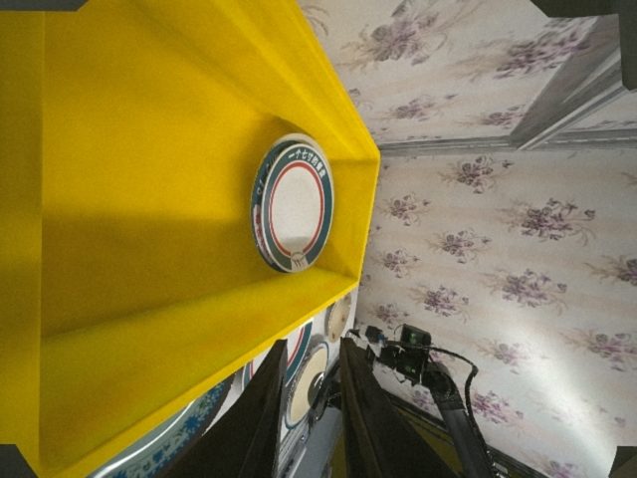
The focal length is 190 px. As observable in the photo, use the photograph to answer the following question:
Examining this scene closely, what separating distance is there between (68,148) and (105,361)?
0.127 m

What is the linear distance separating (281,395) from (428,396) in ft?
3.345

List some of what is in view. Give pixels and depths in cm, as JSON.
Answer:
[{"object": "beige plate", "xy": [339, 306], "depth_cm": 58.6}, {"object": "white plate", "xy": [296, 197], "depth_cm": 28.3}]

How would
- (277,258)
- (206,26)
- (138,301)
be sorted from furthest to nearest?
(277,258) > (138,301) > (206,26)

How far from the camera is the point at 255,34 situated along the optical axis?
13.6cm

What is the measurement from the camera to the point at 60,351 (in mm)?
114

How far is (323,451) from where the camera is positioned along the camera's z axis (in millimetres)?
722

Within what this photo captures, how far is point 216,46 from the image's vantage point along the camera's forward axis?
15.1cm

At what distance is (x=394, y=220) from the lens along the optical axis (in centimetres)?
74.1

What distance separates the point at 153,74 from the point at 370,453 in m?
0.236

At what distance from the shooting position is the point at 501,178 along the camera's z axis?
570mm

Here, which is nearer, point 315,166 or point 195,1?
point 195,1

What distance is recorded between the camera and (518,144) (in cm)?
52.0

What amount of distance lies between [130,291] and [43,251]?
53 mm

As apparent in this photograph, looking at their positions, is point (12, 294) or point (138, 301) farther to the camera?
point (138, 301)

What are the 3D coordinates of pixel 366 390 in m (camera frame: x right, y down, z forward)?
(0.015, 0.047, 0.060)

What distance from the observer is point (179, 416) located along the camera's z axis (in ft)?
0.664

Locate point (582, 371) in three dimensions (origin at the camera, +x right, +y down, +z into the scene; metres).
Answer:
(0.761, 0.383, 0.555)
